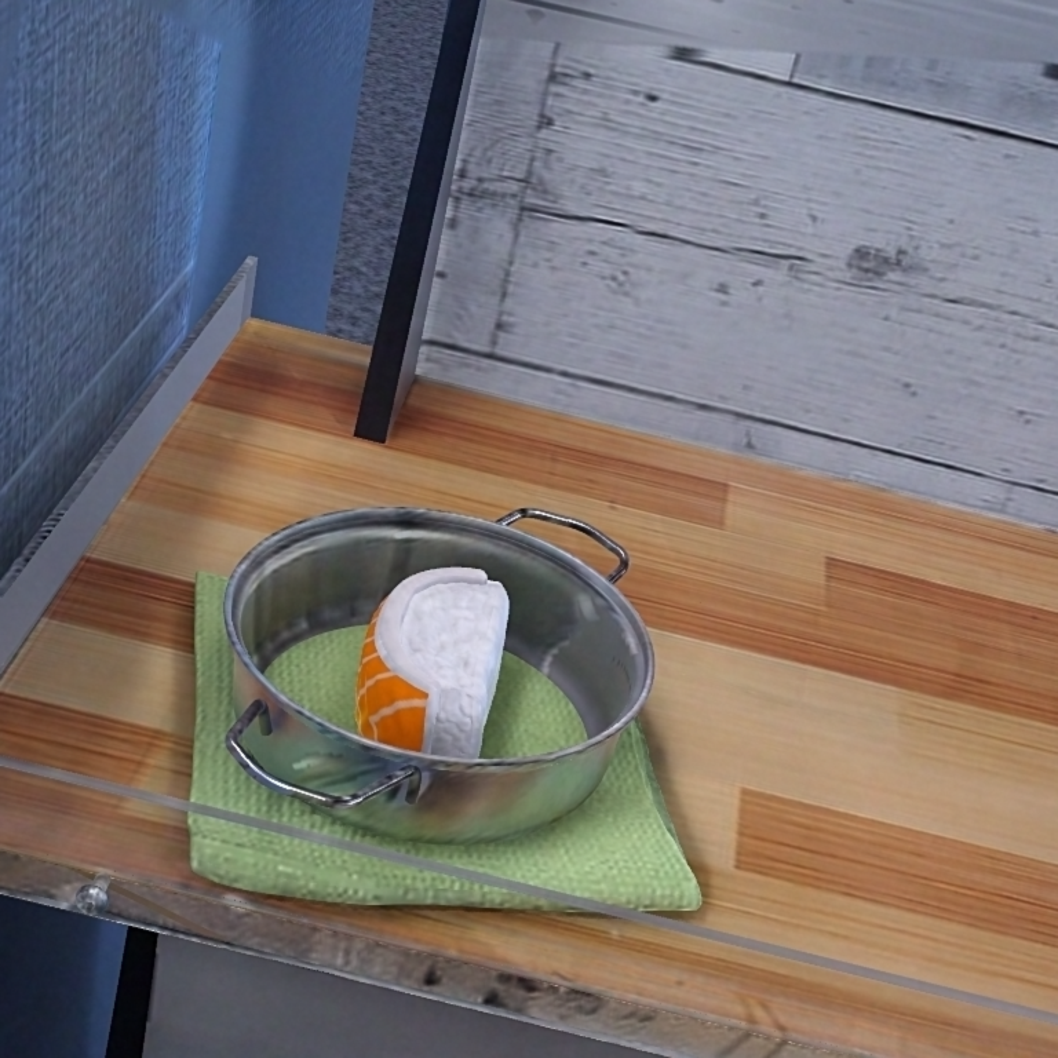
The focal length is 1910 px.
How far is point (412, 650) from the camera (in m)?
0.418
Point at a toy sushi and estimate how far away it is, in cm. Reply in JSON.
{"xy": [431, 664], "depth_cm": 41.4}
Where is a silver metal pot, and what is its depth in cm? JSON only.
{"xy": [566, 593], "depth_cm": 46.3}
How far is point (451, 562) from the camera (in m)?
0.472
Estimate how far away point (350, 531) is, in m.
0.460
